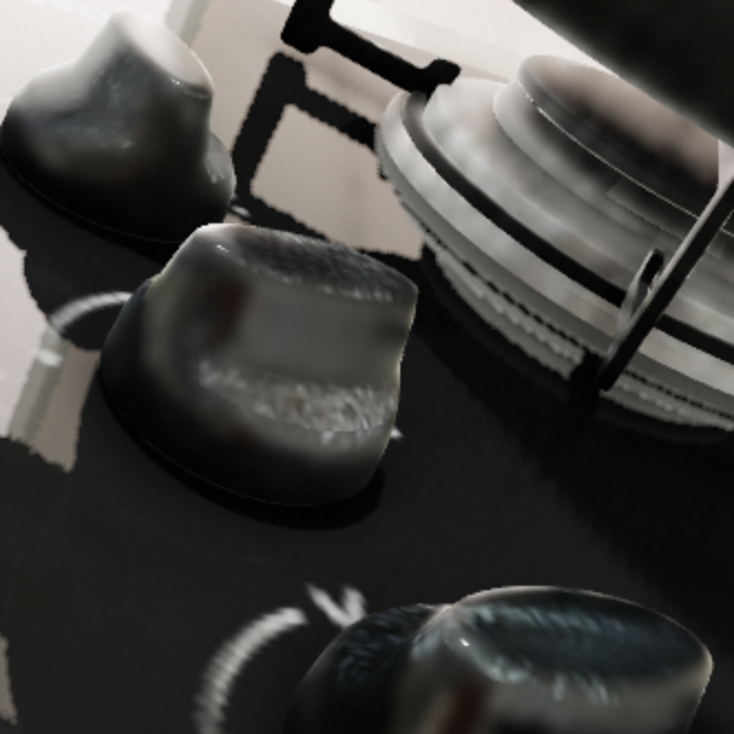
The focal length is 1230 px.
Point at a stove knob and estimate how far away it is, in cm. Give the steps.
Location: (321, 343)
Edge pixels: (119, 313), (397, 406)
Size in the image = √((397 - 119)² + (406 - 313)²) = 293 px
True size ≈ 3.6 cm
Depth = focal length · true size / size in the image = 1230 · 3.6 / 293 = 15.1 cm
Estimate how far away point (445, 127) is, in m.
0.277
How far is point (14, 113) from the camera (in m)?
0.188
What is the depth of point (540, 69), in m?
0.288
